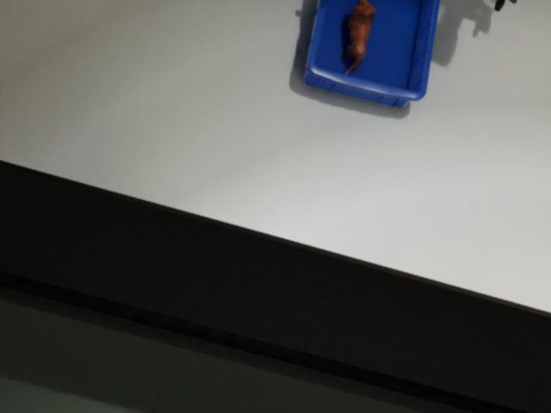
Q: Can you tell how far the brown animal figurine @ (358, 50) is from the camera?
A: 2.58 m
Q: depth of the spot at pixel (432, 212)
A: 2.60 m
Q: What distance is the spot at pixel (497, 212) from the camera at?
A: 2.62 m
